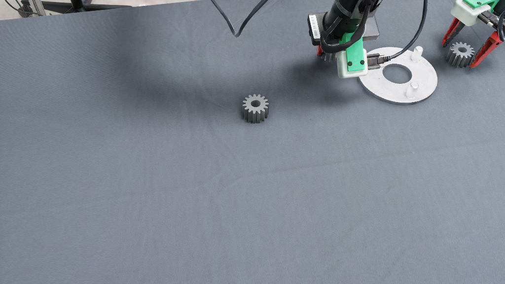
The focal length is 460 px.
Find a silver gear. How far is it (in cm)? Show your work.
Pixel: (454, 53)
Edges: (454, 65), (466, 42)
Apparent span = sqrt((466 - 454)^2 + (65 - 42)^2) = 26 px
True span: about 4.5 cm
Depth = focal length * true span / apparent span = 460 * 4.5 / 26 = 79.6 cm
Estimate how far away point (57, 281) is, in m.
0.588
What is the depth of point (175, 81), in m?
0.806
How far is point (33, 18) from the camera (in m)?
0.908
